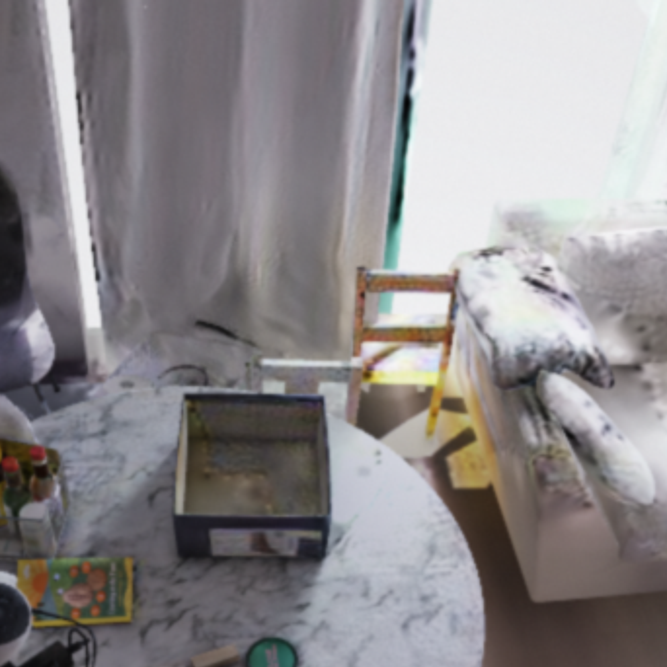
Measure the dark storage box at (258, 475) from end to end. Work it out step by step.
Physical size ≈ 28.0 cm
Opposite edges: (174, 475), (331, 475)
Size in the image = 331 - 174 = 157 px
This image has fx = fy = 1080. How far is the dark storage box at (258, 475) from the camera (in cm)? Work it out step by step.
Distance from the camera = focal length × physical size / size in the image = 1080 × 28.0 / 157 = 192.6 cm
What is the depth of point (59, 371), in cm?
319.0
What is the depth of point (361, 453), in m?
2.126
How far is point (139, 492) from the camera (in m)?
2.005
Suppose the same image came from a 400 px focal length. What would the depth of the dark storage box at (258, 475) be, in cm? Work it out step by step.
Distance from the camera = focal length × physical size / size in the image = 400 × 28.0 / 157 = 71.3 cm
